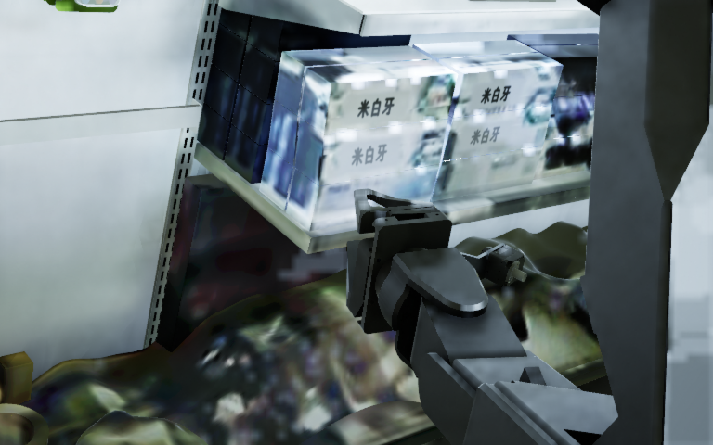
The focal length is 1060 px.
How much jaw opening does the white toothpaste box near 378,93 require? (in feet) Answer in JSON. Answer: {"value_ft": 0.3}
